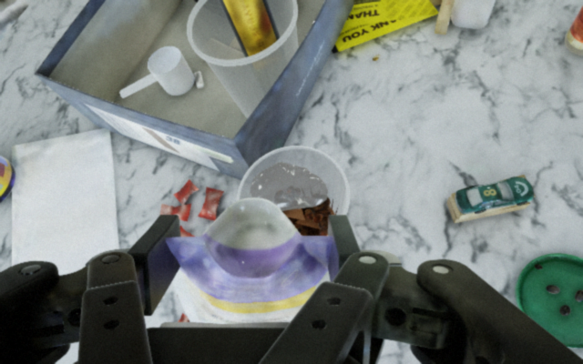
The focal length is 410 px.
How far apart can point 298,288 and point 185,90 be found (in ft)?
1.538

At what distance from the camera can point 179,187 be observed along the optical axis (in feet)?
1.688

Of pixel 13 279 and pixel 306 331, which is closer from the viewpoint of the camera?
pixel 306 331

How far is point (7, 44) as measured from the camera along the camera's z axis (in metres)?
0.687

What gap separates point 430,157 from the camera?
47.2cm

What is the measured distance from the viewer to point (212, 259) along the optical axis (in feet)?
0.458

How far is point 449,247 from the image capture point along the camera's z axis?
16.85 inches

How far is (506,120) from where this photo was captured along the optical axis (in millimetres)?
474

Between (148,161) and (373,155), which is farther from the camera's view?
(148,161)

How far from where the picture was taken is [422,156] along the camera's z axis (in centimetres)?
47.4

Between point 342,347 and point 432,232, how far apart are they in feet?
1.277

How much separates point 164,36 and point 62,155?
0.748 ft

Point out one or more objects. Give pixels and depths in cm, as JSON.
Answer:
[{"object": "wrapped sweet", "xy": [184, 194], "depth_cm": 49.9}, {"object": "toy car", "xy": [482, 197], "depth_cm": 39.4}]

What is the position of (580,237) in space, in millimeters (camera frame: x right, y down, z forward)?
(288, 56, 409)

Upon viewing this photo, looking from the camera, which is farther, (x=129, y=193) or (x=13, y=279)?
(x=129, y=193)

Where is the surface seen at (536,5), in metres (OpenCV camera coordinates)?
(0.317, -0.227, 0.530)

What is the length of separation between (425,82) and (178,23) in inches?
14.91

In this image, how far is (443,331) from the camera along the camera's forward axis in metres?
0.108
